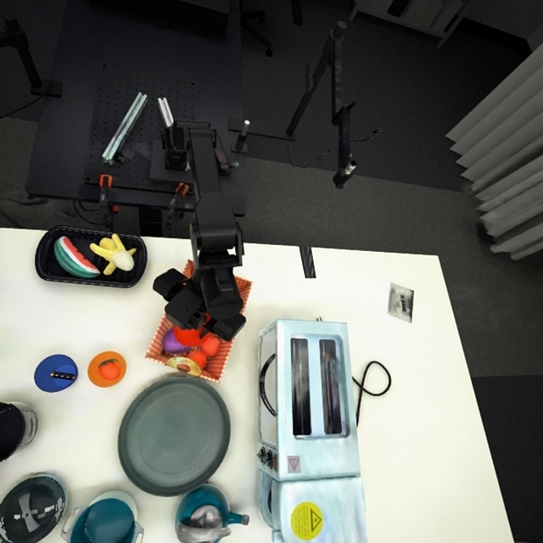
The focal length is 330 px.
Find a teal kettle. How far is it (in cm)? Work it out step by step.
Location: (186, 534)
Endpoints: (176, 533), (228, 502)
Apparent size = √((228 − 176)² + (533 − 502)²) = 61 px
Real size ≈ 12.2 cm
Distance = focal length × real size / apparent size = 330 × 12.2 / 61 = 66.0 cm
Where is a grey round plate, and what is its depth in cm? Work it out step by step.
Location: (158, 428)
Endpoints: (125, 412), (223, 461)
Apparent size = √((223 − 125)² + (461 − 412)²) = 110 px
Real size ≈ 25.1 cm
Distance = focal length × real size / apparent size = 330 × 25.1 / 110 = 75.3 cm
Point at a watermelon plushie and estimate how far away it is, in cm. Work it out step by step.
Location: (70, 260)
Endpoints: (55, 242), (89, 278)
Apparent size = √((89 − 55)² + (278 − 242)²) = 50 px
Real size ≈ 12.2 cm
Distance = focal length × real size / apparent size = 330 × 12.2 / 50 = 80.5 cm
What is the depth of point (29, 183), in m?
0.877
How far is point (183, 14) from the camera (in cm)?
120.1
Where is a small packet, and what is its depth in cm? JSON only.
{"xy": [399, 309], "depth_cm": 109.5}
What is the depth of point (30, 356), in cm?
75.8
